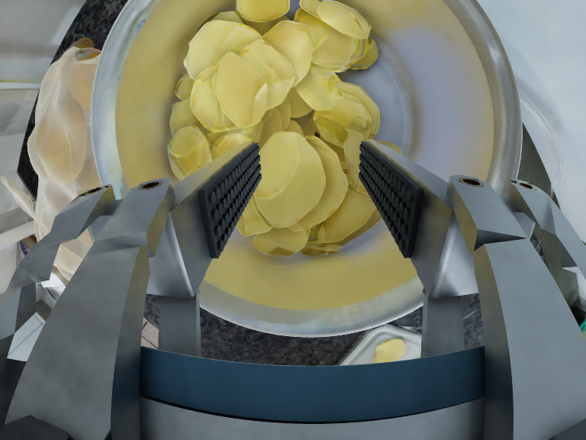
In this image, the depth of the spot at <267, 226> is roughly 209 millimetres.
The distance from the camera to the potato slice at <234, 77> is 166 millimetres.
Measured from the camera, the spot at <257, 302> is 171 millimetres away.
The camera's distance to the spot at <237, 429> comes out to 14 millimetres.
For the spot at <545, 117> versus the spot at <107, 120>, the deeper object is the spot at <545, 117>.
The nearer to the camera, of the spot at <498, 14> and the spot at <482, 237>, is the spot at <482, 237>.
